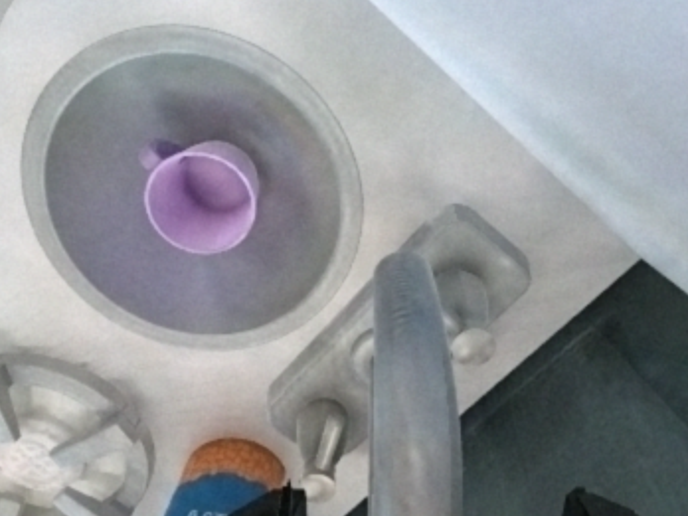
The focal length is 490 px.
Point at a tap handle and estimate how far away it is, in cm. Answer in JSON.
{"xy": [317, 455], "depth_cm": 22.6}
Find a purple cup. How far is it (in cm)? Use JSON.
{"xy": [192, 216], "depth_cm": 27.6}
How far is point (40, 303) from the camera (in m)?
0.258
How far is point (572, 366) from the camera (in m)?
0.322
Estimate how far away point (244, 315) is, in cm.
27.3
